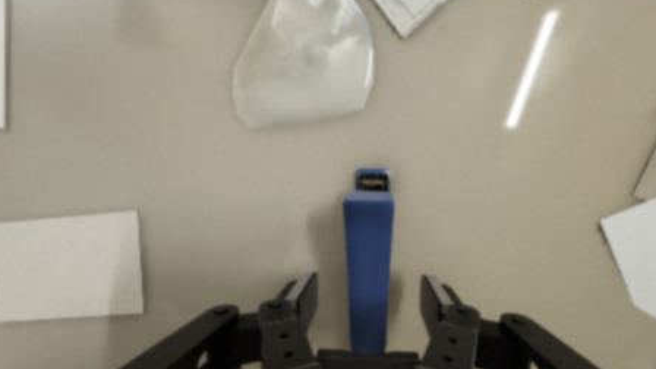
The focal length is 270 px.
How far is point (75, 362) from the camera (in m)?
0.193
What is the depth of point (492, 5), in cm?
15.1
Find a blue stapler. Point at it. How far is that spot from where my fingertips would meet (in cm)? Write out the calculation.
Where the fingertips would meet: pixel (369, 294), depth ≈ 15.1 cm
Blue stapler: pixel (369, 239), depth ≈ 12.4 cm
Ahead = object depth − fingertip depth = 12.4 − 15.1 = -2.7 cm
Right of the fingertips ≈ 0.0 cm
Down from the fingertips ≈ -3.1 cm
Total distance = √(ahead² + right² + down²) = √((-2.7)² + 0.0² + (-3.1)²) = 4.1 cm
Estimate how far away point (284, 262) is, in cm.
17.8
